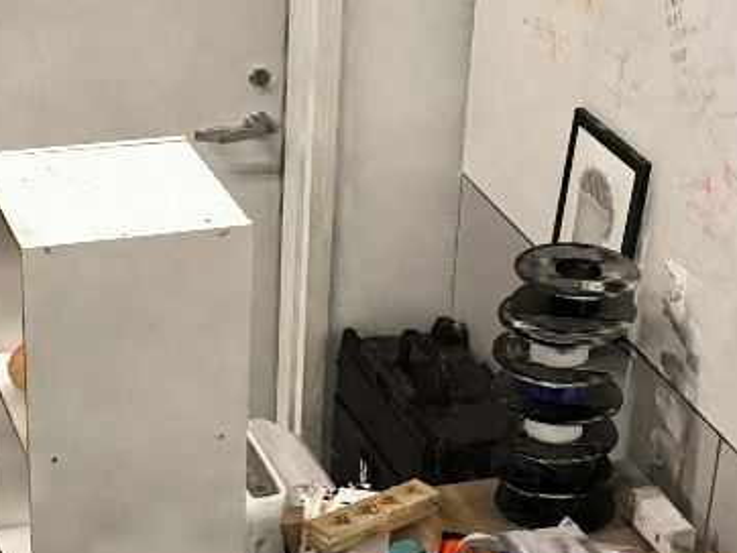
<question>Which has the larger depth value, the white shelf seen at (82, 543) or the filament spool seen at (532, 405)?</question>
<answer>The filament spool</answer>
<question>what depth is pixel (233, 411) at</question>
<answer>About 2.47 m</answer>
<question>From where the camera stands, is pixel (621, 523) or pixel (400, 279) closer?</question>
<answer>Pixel (621, 523)</answer>
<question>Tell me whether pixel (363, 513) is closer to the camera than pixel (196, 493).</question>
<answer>No</answer>
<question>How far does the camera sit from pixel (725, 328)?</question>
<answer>About 2.87 m</answer>
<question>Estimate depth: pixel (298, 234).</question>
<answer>About 3.81 m</answer>
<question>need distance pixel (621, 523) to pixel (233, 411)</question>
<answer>About 0.84 m</answer>
